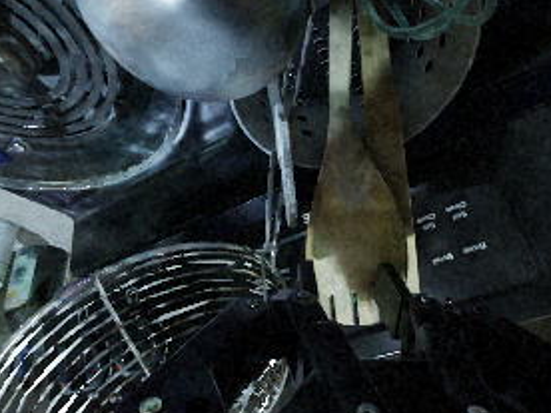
the steel ladle at pixel column 158, row 2 depth: 8.4 centimeters.
the spot at column 354, row 240 distance to camera: 17.9 centimeters.
the wooden slotted utensil at pixel column 346, row 242 vs the spot at column 176, row 382 depth delta: 10.2 centimeters.
the spot at column 74, row 204 depth: 47.9 centimeters.
